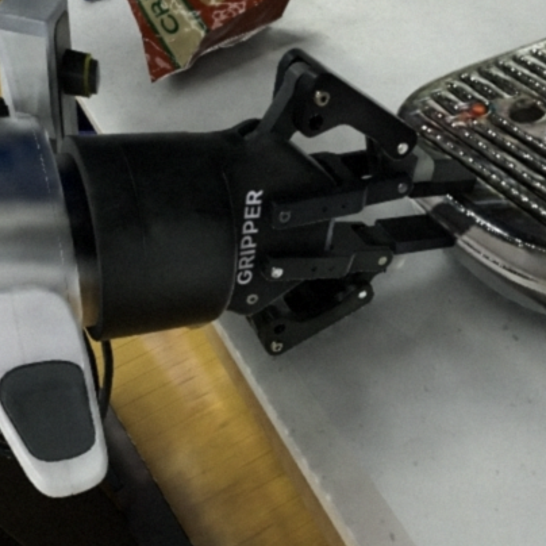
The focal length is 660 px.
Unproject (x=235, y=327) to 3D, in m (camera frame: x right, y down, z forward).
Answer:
(-0.019, 0.029, 0.351)

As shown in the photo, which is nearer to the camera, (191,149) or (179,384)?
(191,149)

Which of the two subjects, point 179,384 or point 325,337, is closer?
point 325,337

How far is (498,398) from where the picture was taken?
28.4 centimetres

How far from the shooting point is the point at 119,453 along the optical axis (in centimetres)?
124.3

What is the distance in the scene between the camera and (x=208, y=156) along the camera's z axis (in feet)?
0.795

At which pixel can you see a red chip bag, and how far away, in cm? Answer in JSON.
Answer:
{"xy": [166, 11], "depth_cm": 56.6}

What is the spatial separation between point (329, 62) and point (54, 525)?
0.847 meters

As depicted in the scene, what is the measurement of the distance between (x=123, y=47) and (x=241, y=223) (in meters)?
0.427

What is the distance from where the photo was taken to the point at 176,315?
9.60 inches

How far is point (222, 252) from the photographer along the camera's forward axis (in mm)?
236

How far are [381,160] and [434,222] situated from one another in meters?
0.063

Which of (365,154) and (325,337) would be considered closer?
(365,154)

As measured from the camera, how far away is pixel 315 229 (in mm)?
279

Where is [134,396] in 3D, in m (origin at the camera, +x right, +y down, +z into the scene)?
(-0.299, 0.270, 1.449)

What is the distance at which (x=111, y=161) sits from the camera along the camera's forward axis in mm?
229

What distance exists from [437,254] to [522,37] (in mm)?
240

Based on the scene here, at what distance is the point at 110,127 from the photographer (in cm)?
53.2
